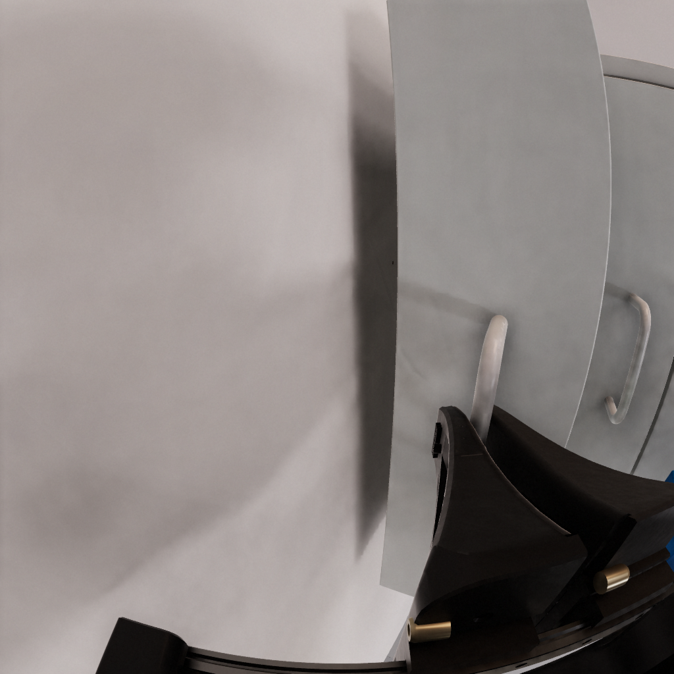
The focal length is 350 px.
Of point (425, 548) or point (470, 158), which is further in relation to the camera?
point (425, 548)

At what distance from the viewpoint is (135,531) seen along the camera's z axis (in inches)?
2.49

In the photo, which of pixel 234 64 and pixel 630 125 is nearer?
pixel 234 64

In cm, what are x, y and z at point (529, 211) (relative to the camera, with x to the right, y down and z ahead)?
(6.0, -3.9, 9.3)

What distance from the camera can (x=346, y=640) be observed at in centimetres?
23.5

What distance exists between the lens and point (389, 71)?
0.475 feet

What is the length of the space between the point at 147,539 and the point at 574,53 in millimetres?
182

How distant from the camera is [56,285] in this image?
1.80 inches

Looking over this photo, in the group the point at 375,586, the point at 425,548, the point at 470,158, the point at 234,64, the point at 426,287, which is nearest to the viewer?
the point at 234,64

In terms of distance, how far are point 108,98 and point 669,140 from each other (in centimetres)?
23.1

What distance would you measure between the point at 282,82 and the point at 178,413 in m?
0.095

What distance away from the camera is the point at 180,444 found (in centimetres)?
7.5

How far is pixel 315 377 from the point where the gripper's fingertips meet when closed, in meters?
0.055

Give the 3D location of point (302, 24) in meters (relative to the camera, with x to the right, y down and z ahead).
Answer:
(-0.012, -0.104, 0.084)

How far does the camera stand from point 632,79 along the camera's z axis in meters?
0.103

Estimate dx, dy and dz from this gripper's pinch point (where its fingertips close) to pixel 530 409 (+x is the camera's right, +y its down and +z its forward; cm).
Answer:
(2.9, -0.4, 0.3)

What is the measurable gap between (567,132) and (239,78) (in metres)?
0.096

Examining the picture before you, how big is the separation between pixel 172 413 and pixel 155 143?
59 mm

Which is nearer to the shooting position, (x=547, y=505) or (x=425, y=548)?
(x=547, y=505)

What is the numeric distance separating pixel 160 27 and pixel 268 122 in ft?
0.136

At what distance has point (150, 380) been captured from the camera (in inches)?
2.61

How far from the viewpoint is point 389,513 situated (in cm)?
16.3

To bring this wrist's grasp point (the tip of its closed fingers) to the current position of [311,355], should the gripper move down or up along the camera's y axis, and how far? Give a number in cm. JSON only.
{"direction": "up", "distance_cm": 2.4}

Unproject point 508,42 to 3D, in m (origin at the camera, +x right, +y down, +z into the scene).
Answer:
(0.055, -0.095, 0.075)

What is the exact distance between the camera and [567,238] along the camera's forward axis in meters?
0.089

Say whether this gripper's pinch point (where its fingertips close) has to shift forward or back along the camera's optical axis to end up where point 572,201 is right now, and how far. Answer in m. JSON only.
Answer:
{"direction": "back", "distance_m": 0.024}

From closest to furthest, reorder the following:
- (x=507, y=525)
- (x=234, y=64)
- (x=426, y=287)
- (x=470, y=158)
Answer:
(x=507, y=525), (x=234, y=64), (x=470, y=158), (x=426, y=287)
